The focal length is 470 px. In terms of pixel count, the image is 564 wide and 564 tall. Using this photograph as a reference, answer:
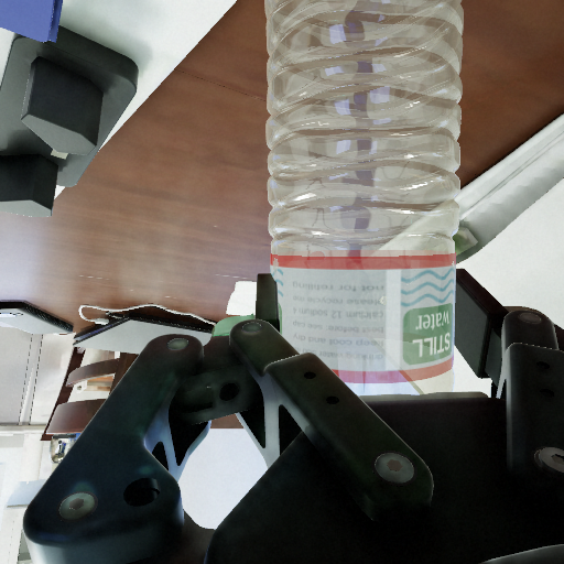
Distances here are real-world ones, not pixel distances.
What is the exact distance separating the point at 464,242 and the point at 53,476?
1.326 ft

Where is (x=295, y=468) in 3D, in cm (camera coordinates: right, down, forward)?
(0.2, 3.2, 8.0)

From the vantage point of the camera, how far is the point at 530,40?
256 mm

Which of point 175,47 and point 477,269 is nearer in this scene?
point 175,47

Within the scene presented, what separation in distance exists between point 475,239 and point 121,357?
0.88 metres

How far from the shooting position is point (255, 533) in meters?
0.07

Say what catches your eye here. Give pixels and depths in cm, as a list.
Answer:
- black phone [44,325]: 78.7 cm

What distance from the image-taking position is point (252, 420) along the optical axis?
123 mm

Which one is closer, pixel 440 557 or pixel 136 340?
pixel 440 557

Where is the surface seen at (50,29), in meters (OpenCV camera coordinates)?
(-0.090, -0.098, 0.182)

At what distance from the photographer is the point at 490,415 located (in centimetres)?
9.2

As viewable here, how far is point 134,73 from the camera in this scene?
25.3cm

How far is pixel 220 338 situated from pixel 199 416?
0.02 meters

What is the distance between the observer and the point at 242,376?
11.8cm

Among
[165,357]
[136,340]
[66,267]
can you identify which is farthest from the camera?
[136,340]

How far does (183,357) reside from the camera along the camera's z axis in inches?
4.29

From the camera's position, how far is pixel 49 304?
2.356 feet
